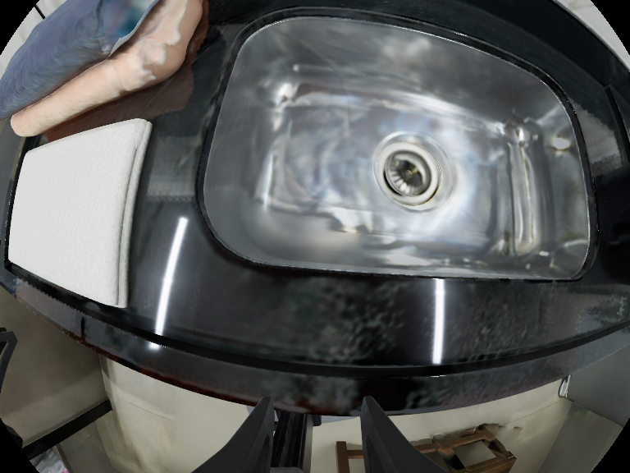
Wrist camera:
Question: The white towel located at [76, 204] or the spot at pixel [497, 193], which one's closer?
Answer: white towel located at [76, 204]

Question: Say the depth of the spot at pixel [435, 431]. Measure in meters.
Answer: 0.974

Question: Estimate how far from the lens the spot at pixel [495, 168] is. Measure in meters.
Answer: 0.368

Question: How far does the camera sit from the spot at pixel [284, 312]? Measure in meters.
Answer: 0.201

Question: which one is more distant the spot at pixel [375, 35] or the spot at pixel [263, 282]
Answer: spot at pixel [375, 35]

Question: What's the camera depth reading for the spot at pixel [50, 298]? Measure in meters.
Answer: 0.188

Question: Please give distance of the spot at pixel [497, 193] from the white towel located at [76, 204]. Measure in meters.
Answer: 0.629

